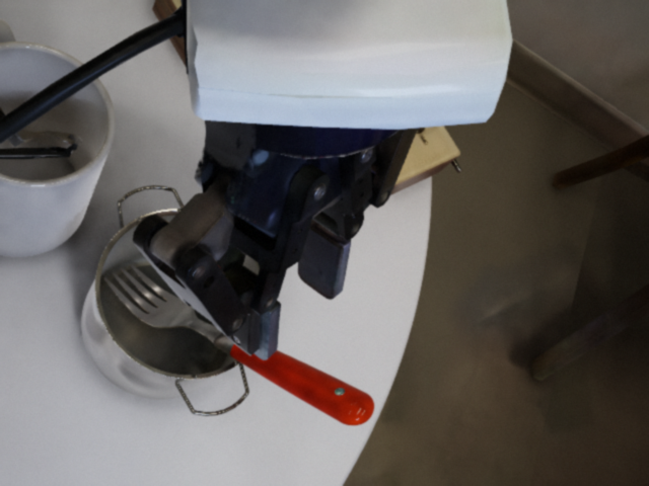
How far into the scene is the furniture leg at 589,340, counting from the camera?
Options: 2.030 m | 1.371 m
1.371 m
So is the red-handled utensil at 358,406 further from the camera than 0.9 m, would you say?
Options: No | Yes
No
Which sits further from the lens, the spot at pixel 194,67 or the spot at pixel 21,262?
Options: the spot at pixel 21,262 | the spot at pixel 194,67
the spot at pixel 21,262
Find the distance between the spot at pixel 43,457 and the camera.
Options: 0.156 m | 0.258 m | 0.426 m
0.426 m
